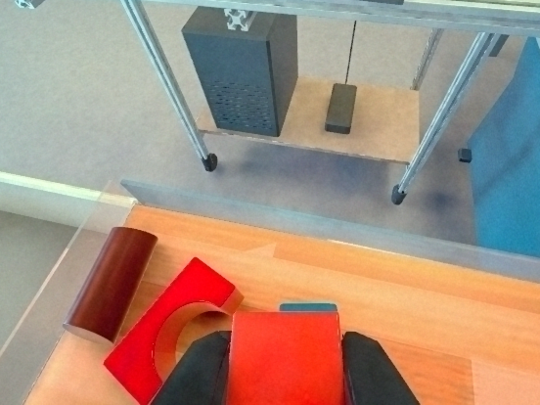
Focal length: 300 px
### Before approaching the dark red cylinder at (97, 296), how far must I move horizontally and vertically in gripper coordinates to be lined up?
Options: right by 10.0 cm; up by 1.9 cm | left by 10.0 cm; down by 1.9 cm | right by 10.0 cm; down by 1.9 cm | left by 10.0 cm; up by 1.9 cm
left by 10.0 cm; down by 1.9 cm

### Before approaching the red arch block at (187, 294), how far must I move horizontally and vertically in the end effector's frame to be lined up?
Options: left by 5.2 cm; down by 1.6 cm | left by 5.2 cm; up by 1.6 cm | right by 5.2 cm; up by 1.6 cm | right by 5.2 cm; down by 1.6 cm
left by 5.2 cm; down by 1.6 cm

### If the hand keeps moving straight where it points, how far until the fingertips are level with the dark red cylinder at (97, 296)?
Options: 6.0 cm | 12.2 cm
6.0 cm

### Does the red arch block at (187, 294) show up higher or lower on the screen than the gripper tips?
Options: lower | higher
higher

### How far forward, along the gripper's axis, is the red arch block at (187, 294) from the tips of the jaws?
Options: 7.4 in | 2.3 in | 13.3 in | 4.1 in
2.3 in

